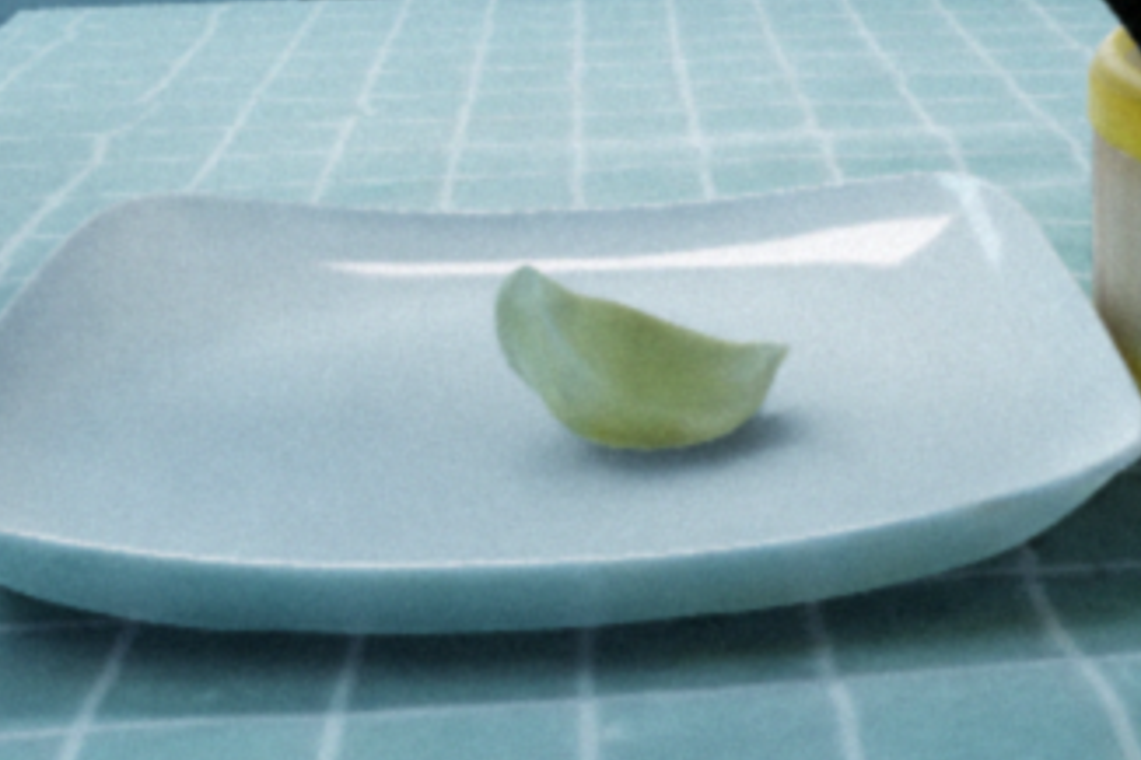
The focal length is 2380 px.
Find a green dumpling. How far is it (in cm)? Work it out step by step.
Position in the image: (694, 390)
Opposite edges: (497, 334), (755, 413)
Size in pixels = sqrt((755 - 497)**2 + (413 - 334)**2) = 270 px
Real size ~ 5.3 cm
Distance from the camera = focal length * real size / size in pixels = 2380 * 5.3 / 270 = 46.7 cm
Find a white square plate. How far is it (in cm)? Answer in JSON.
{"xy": [957, 372], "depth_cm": 51.7}
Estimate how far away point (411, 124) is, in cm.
81.7
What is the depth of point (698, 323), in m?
0.56
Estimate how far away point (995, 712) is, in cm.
35.8
